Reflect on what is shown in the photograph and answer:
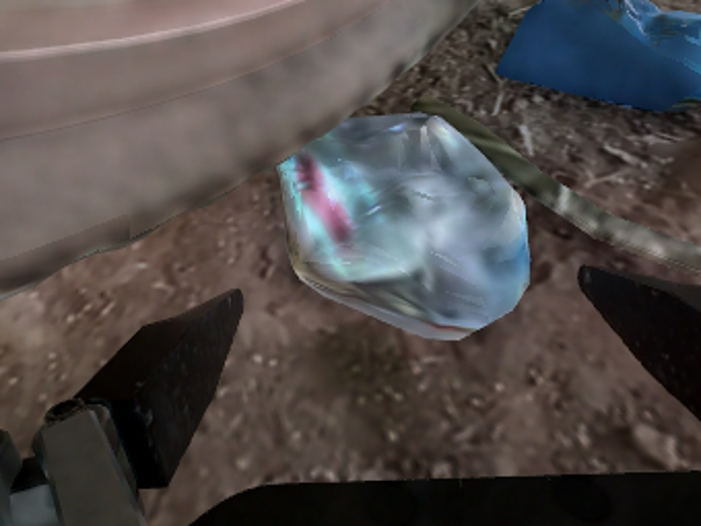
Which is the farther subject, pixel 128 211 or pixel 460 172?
pixel 460 172

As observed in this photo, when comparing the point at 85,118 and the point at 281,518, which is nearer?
the point at 281,518

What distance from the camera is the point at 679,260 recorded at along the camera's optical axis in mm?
134

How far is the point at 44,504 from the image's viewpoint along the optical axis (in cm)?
5.9

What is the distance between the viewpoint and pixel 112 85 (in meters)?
0.07

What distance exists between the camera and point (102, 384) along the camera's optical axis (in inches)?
2.81

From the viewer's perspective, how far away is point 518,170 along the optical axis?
0.529 ft

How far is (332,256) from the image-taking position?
0.470 feet

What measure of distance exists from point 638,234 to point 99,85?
16.1cm

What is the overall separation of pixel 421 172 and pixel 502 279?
47 millimetres

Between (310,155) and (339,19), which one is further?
(310,155)

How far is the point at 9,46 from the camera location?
0.06 metres

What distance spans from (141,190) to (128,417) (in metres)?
0.04

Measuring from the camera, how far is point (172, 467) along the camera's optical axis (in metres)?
0.08

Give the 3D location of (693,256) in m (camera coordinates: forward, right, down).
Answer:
(0.135, 0.113, -0.002)

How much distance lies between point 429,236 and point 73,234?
97 millimetres

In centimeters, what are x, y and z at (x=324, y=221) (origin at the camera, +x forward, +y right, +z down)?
(14.8, -0.9, -1.5)

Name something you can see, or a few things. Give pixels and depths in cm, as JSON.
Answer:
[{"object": "crumpled blue wrapper", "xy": [584, 54], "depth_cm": 18.9}]
